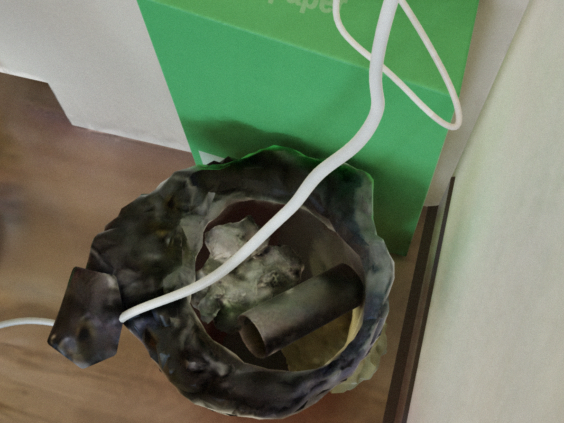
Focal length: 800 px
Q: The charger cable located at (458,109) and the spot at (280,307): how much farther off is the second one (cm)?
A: 23.1 cm
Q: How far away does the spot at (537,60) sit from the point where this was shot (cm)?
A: 49.7 cm
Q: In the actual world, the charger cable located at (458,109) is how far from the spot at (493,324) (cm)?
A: 12.0 cm
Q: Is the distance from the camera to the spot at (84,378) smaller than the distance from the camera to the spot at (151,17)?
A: nope
